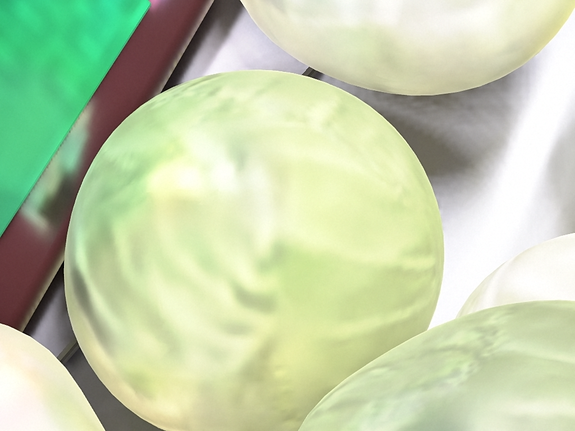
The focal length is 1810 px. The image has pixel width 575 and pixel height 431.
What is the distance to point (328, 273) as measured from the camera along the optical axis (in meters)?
0.466

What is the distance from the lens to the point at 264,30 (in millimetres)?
545

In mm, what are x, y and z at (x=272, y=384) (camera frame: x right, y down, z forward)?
(-4, 44, 471)

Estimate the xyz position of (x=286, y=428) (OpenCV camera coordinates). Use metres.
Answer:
(0.000, 0.058, 0.488)

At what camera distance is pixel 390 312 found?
48.0 centimetres

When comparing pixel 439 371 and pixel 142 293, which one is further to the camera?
pixel 142 293

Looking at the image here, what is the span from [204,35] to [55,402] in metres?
0.164

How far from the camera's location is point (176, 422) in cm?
48.9

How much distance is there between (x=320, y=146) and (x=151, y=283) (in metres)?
0.058

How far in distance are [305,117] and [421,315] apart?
0.063 meters

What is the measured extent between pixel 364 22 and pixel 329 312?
83 millimetres

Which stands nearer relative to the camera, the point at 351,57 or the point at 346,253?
the point at 346,253

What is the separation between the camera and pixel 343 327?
47.1cm

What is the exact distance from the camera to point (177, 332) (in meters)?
0.475

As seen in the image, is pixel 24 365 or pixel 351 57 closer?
pixel 24 365

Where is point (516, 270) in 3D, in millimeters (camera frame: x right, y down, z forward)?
(62, 15, 489)

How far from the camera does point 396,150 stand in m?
0.498

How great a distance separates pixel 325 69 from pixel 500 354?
15.8 cm

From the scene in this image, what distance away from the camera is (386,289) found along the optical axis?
0.477 m

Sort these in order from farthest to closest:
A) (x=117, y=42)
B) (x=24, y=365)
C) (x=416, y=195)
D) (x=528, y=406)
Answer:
(x=117, y=42)
(x=416, y=195)
(x=24, y=365)
(x=528, y=406)

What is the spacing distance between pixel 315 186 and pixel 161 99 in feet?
0.207

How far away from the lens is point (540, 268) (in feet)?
1.579

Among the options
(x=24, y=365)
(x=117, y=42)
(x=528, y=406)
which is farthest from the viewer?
(x=117, y=42)
